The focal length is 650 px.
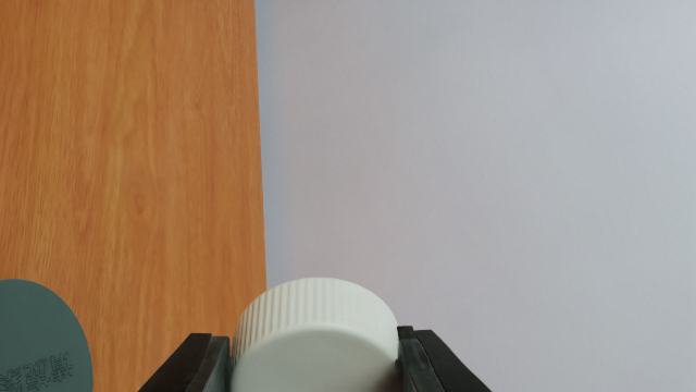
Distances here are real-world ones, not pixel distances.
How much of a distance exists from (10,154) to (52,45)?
3.09 inches

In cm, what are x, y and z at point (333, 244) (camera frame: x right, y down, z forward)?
(-1.3, 4.3, 57.5)

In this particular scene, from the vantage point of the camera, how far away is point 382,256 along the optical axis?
555 mm

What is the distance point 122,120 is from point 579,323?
35.0 cm

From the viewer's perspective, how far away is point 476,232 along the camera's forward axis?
0.53m

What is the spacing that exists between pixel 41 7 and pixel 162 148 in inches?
4.69

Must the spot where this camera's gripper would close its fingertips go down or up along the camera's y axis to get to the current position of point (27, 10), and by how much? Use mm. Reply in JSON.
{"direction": "up", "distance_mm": 124}

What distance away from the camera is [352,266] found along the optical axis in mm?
561

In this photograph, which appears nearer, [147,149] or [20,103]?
[20,103]

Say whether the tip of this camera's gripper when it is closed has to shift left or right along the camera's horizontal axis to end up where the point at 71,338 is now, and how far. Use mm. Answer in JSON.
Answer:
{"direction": "left", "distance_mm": 71}

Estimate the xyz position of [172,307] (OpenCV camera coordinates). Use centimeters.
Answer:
(-11.1, 7.1, 41.3)

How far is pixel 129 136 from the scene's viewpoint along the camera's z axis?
0.41m

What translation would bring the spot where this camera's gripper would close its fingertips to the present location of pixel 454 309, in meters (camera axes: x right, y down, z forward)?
(0.089, 0.065, 0.422)

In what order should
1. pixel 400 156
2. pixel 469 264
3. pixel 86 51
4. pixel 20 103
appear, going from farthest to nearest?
pixel 400 156 > pixel 469 264 > pixel 86 51 > pixel 20 103

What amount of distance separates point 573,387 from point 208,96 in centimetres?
35.5

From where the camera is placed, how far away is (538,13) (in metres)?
0.59

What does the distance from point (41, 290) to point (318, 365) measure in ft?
0.38

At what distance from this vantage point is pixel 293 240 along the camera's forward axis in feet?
1.94

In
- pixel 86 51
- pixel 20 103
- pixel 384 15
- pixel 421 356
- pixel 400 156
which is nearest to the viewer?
pixel 421 356

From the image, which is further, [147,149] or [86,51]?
[147,149]

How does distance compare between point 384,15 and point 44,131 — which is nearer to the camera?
point 44,131

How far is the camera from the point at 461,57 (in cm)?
60.0

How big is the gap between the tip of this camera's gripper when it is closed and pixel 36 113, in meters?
0.29

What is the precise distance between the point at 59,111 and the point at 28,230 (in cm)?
7.4

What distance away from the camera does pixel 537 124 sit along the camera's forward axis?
55.0 cm

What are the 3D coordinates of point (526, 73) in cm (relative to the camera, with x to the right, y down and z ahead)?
(15.6, -10.7, 57.1)

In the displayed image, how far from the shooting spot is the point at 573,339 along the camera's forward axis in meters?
0.48
